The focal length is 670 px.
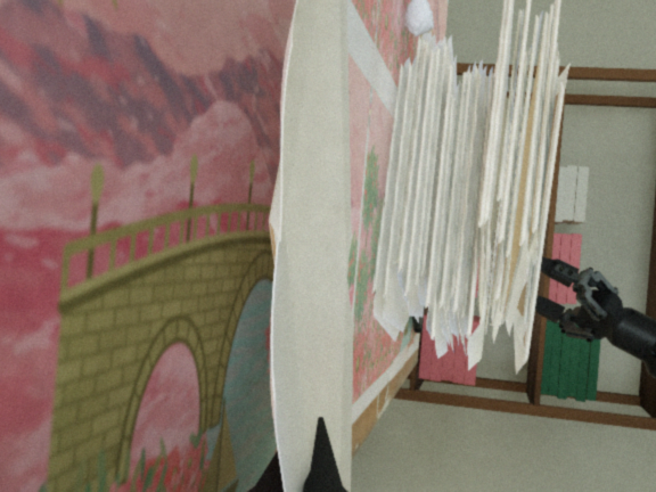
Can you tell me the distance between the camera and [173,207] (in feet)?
0.575

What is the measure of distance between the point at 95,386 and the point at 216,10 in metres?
0.108

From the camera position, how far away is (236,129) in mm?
212

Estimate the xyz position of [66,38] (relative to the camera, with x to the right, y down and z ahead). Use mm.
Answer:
(-49, -39, 128)

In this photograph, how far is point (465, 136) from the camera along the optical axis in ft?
1.652

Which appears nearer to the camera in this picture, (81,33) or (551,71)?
(81,33)

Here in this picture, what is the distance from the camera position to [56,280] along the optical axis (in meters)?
0.131

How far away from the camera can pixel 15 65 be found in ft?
0.380

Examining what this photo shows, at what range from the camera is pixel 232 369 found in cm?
22.6

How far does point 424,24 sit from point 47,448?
462 mm

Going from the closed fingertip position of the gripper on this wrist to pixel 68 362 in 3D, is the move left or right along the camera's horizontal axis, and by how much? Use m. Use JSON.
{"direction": "left", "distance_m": 0.048}

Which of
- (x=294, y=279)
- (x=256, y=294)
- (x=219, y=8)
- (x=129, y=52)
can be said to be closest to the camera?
(x=294, y=279)

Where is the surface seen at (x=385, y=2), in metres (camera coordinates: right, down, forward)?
(0.039, -0.163, 0.447)

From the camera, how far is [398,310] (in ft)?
1.892

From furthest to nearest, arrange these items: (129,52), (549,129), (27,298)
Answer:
(549,129) > (129,52) > (27,298)

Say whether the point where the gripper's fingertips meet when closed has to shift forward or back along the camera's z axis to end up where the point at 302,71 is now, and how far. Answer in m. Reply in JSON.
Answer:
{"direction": "back", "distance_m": 0.039}

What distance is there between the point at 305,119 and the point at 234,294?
0.113 meters

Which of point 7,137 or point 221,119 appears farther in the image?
point 221,119

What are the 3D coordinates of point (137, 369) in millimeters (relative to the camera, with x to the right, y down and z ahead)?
(-46, 30, 164)

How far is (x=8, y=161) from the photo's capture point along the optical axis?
0.381 feet

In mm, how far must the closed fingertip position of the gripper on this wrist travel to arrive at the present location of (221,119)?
94

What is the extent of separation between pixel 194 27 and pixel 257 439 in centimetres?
15.4

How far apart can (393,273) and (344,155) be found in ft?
0.736

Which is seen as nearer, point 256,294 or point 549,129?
point 256,294

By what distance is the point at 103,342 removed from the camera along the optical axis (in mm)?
149

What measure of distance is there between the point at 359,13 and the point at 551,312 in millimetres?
580

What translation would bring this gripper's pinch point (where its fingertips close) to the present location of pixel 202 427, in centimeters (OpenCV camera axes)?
(-3.5, 1.5, 5.0)
